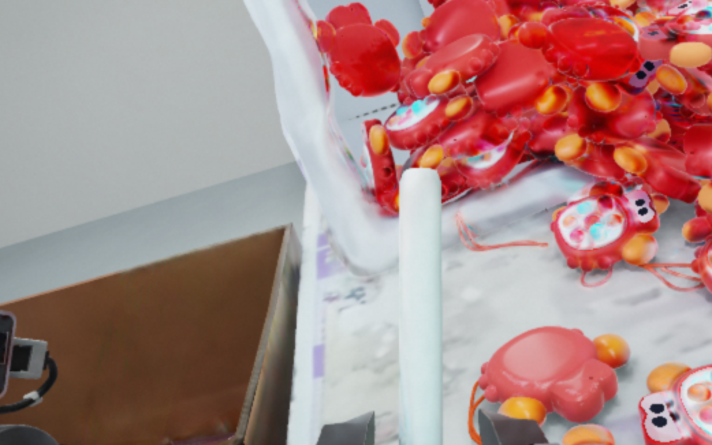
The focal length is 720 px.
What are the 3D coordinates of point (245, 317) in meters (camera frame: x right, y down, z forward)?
(-0.144, 0.126, 0.959)

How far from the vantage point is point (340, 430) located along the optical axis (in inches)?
7.40

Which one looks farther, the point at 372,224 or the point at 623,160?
the point at 372,224

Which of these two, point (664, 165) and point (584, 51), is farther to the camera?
point (664, 165)

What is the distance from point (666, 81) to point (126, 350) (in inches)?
28.84

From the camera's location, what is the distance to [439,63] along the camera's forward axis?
0.725 m

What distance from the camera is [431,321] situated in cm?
25.1

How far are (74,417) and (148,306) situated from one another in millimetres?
209

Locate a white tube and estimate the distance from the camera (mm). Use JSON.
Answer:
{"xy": [425, 369], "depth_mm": 247}

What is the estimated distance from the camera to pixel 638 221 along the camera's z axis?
25.69 inches

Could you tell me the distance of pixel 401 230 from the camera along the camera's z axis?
263mm

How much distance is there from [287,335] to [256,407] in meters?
0.166

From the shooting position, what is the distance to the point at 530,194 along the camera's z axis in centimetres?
78.0

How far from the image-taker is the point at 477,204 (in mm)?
771

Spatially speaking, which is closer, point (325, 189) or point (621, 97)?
point (621, 97)

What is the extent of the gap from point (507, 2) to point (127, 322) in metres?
0.620

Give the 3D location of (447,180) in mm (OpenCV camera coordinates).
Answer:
(97, -43, 754)

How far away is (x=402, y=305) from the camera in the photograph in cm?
25.6
